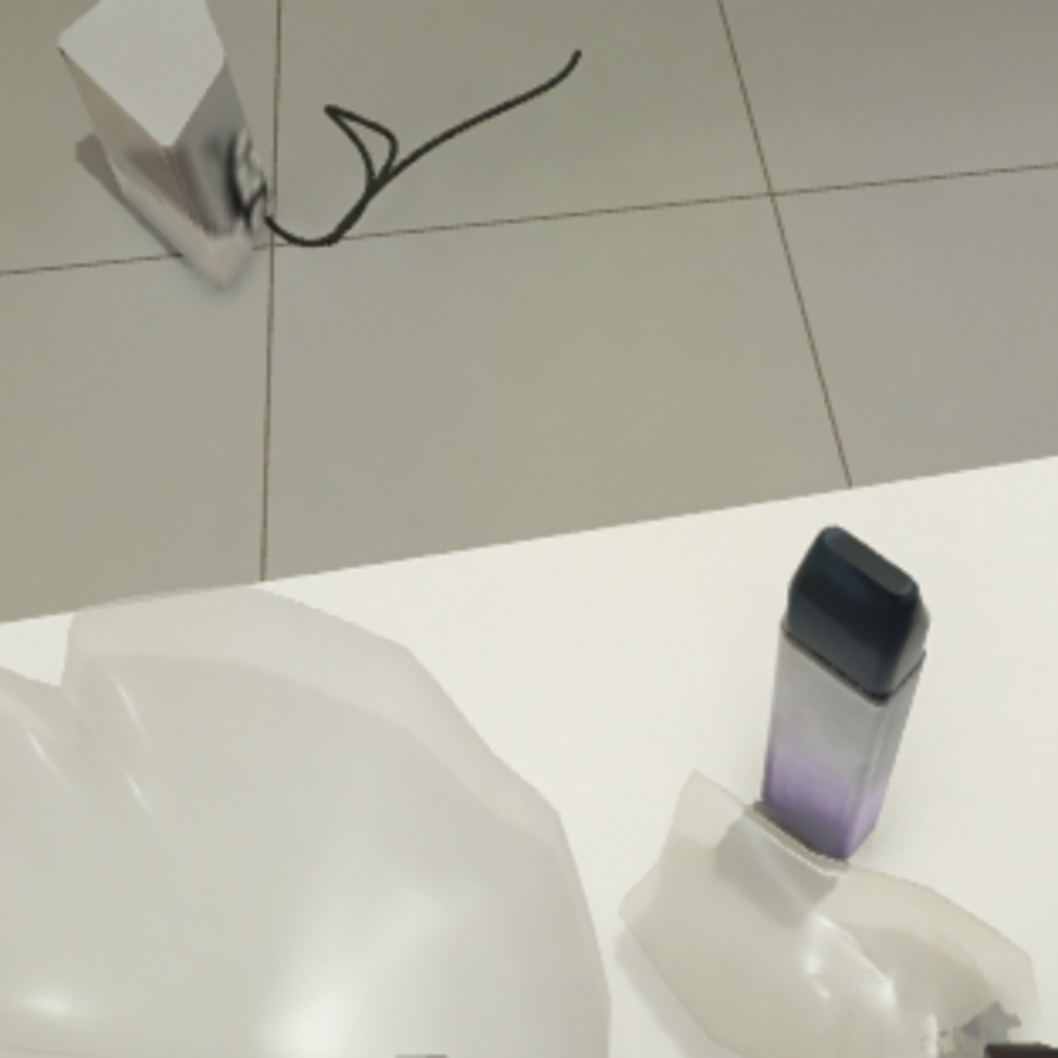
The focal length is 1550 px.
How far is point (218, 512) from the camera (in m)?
1.24
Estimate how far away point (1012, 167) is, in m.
1.44
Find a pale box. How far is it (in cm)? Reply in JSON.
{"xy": [211, 207], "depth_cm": 130.1}
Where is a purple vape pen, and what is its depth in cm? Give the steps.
Pixel: (843, 779)
Edges: (768, 728), (895, 759)
Span in the image = √((895 - 768)² + (759 - 728)²) = 131 px
Actual span ≈ 2.5 cm
Depth = focal length · actual span / span in the image = 1550 · 2.5 / 131 = 29.6 cm
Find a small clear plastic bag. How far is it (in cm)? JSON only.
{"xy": [860, 948], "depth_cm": 28.5}
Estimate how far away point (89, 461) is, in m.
1.27
